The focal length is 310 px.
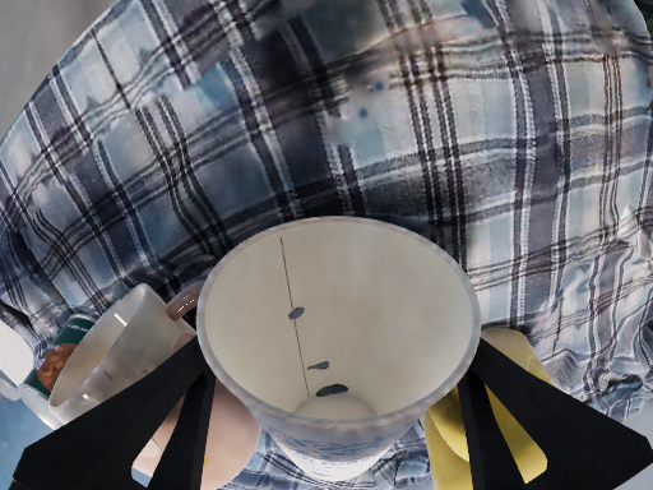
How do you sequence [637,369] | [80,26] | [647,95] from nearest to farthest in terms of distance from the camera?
[647,95] < [637,369] < [80,26]

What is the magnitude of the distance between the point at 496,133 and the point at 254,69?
3.94 inches

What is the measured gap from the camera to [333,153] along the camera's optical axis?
118mm

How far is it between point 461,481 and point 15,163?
28.7 cm

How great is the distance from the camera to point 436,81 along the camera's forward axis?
103 mm

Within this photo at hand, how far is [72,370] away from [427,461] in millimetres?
284

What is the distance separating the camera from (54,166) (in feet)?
0.373

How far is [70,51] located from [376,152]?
149 mm

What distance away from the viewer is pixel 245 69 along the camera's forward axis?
0.331 feet

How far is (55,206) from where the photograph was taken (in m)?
0.125

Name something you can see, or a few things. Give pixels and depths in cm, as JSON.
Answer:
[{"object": "white paper cup", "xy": [415, 319], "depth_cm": 13.0}]

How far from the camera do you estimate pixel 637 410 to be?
0.589 ft

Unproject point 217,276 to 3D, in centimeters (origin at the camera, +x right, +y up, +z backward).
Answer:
(-3.7, -1.1, -10.1)

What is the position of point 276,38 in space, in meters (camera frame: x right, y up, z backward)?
(-0.018, 0.074, -0.094)

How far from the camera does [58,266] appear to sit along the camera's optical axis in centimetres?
14.7

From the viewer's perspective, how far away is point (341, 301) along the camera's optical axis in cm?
15.1

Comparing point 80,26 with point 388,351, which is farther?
point 80,26

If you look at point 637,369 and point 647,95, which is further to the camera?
point 637,369
